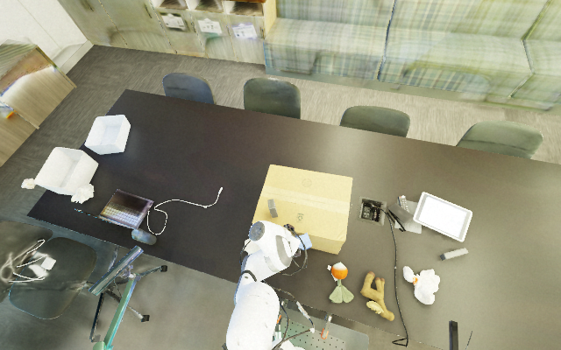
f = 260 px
the white tub @ <104, 141> real width	0.26 meters.
farthest of the brown plush toy @ <379, 294> and the white crate @ <74, 163>	The white crate.
width (the tablet @ <437, 219>)	0.18 meters.
nearest pick (the white tub @ <104, 141>, the laptop @ <135, 213>)	The laptop.
the tablet @ <437, 219> depth	1.47 meters.
